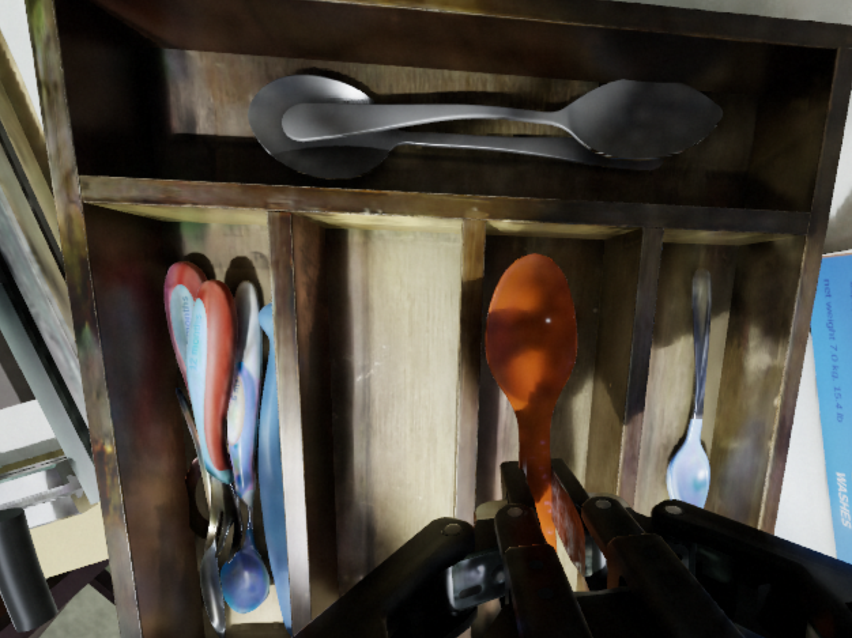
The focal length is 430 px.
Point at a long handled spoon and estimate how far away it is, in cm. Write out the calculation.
Pixel: (670, 112)
Endpoints: (281, 119), (719, 119)
Apparent span = 719 - 281 = 438 px
True span ~ 18.9 cm
Distance = focal length * true span / apparent span = 430 * 18.9 / 438 = 18.6 cm
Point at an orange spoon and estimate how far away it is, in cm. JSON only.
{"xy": [519, 363], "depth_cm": 15.7}
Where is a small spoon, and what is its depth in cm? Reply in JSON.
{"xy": [682, 468], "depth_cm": 22.9}
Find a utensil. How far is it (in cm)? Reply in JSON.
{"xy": [215, 312], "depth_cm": 17.6}
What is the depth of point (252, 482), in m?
0.20
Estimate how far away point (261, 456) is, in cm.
20.1
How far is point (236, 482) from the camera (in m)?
0.20
